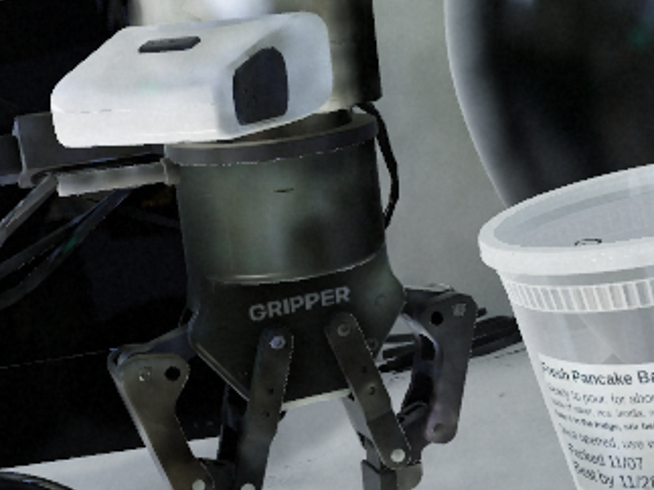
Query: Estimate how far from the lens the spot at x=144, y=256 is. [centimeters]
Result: The z-distance from the camera to the spot at x=144, y=256 is 72.3 centimetres.
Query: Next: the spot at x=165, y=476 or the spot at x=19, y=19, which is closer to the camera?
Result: Between the spot at x=165, y=476 and the spot at x=19, y=19, the lens is nearest to the spot at x=165, y=476.
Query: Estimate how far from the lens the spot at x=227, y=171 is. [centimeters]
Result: The spot at x=227, y=171 sits 52.5 centimetres from the camera.
